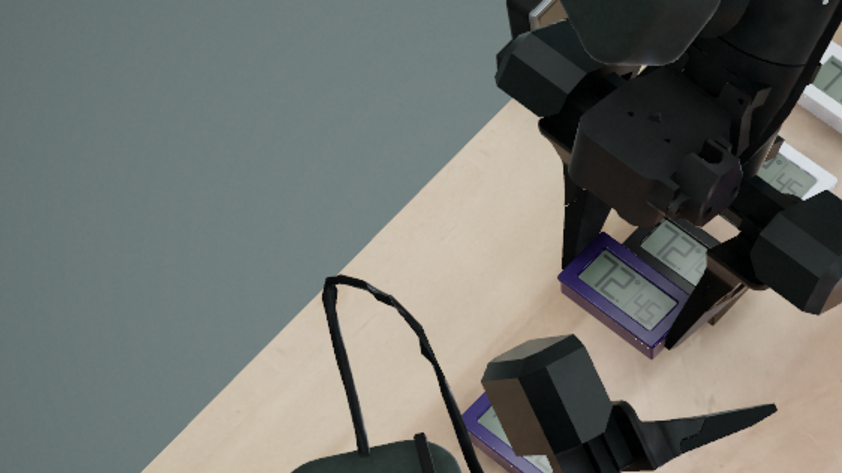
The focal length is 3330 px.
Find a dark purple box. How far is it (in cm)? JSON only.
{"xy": [609, 277], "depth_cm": 151.5}
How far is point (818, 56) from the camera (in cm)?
137.2
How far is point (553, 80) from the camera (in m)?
1.470
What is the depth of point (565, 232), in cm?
151.4
